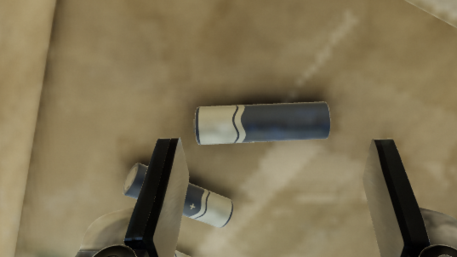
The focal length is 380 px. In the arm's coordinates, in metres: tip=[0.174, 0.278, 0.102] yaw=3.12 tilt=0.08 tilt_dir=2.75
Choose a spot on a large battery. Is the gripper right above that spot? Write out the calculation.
Large battery: at (247, 122)
Going straight down, the gripper lands at: (273, 131)
Gap right in the image ≈ -0.009 m
Gap up in the image ≈ 0.003 m
Image right, in the arm's axes = (cos(yaw), sin(yaw)) = (cos(3.12), sin(3.12)) = (-1.000, 0.022)
Image up, in the arm's axes = (-sin(yaw), cos(yaw)) = (-0.022, -1.000)
Move = gap right × image right + gap up × image up = -0.009 × (-1.000, 0.022) + 0.003 × (-0.022, -1.000) = (0.009, -0.003) m
Goal = tip + move = (0.174, 0.278) + (0.009, -0.003) = (0.183, 0.275) m
Length of the move = √(0.009² + (-0.003)²) = 0.009 m
Lined up (within 0.02 m)? 0.009 < 0.02, so yes
